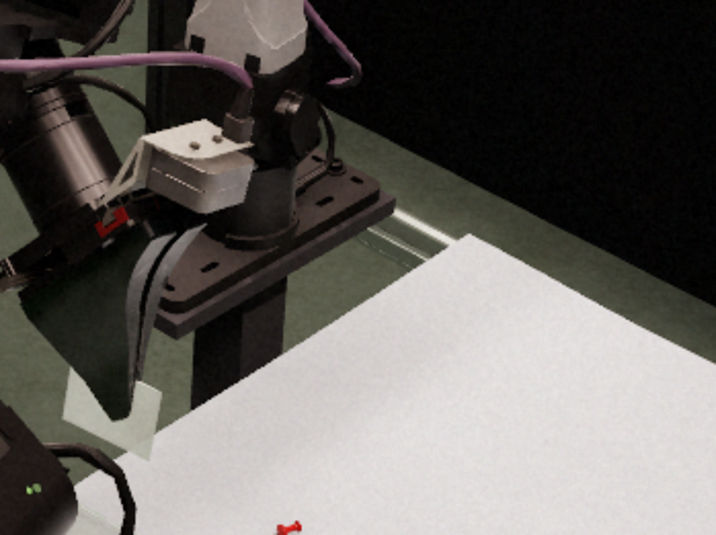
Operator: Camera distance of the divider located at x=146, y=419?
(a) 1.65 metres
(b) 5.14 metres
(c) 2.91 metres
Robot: (a)
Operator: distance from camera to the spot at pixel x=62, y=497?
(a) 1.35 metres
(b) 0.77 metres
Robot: (a)
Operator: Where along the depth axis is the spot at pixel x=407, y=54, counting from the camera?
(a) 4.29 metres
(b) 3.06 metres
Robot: (b)
